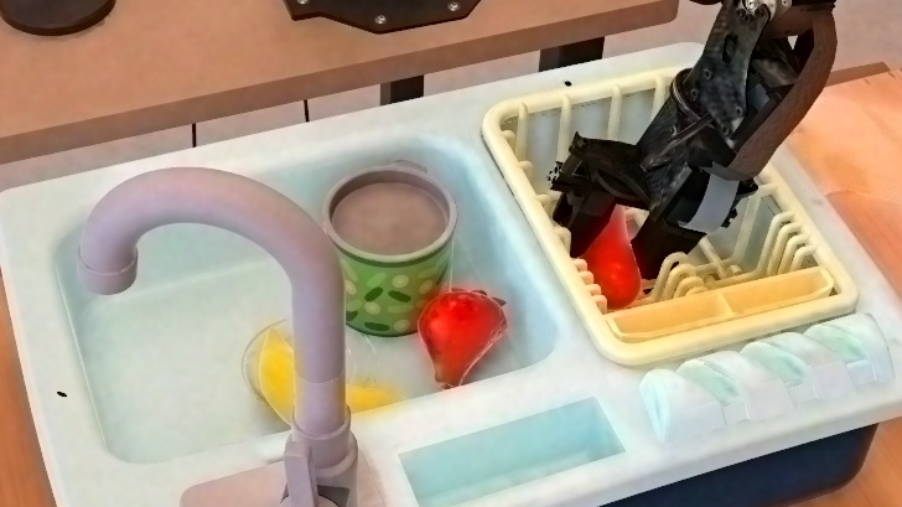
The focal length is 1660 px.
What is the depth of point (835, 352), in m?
0.73
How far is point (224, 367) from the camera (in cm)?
80.2
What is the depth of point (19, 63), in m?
1.03
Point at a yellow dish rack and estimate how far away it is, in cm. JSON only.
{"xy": [735, 298], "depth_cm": 77.3}
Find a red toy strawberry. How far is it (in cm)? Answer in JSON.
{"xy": [466, 314], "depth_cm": 77.8}
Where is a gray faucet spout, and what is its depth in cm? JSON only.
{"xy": [255, 210], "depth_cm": 54.7}
